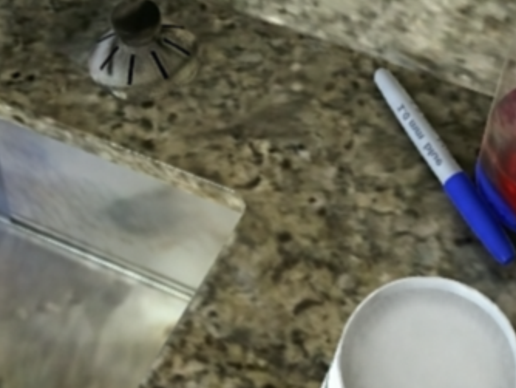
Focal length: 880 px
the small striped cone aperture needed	0.059 m
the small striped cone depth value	0.481 m
